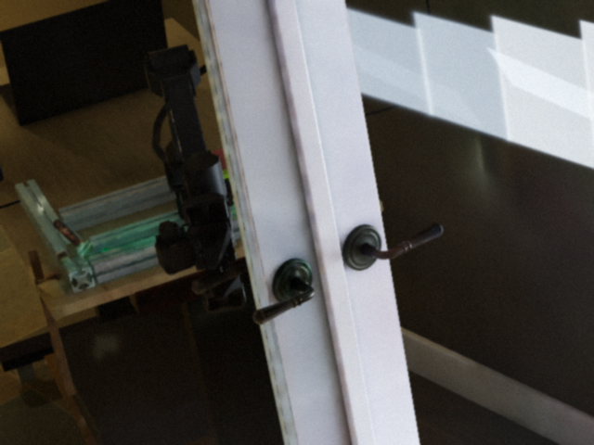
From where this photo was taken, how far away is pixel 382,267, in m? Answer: 2.54
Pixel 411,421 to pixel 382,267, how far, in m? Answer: 0.27
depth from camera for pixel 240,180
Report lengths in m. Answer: 2.34
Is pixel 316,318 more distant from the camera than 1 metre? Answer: Yep
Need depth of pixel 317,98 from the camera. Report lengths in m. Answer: 2.38
